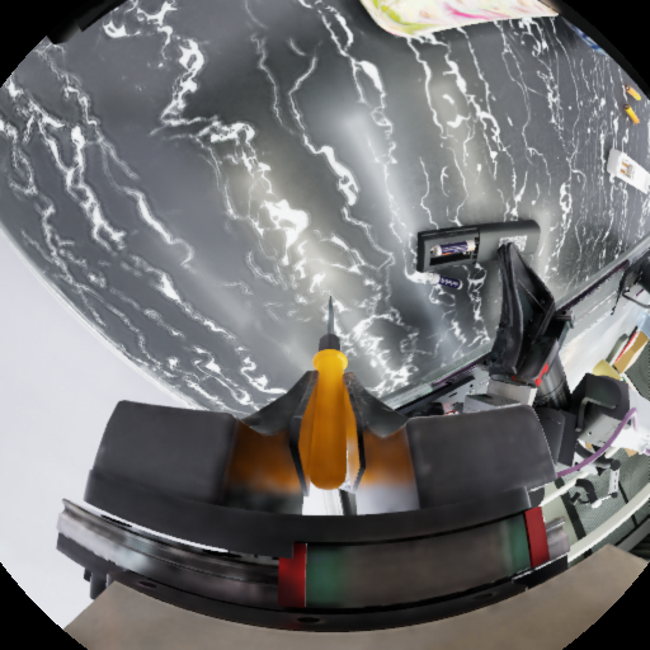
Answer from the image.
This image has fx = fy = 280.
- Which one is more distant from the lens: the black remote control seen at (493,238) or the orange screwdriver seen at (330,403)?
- the black remote control
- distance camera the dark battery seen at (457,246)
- around 0.223 meters
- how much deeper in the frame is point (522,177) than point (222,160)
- around 0.033 meters
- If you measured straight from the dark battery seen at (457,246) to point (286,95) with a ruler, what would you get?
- around 0.187 meters
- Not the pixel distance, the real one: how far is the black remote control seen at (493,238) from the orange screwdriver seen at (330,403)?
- around 0.224 meters
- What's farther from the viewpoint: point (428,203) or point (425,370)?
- point (425,370)
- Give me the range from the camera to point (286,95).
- around 0.141 meters
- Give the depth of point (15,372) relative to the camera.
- around 0.149 meters
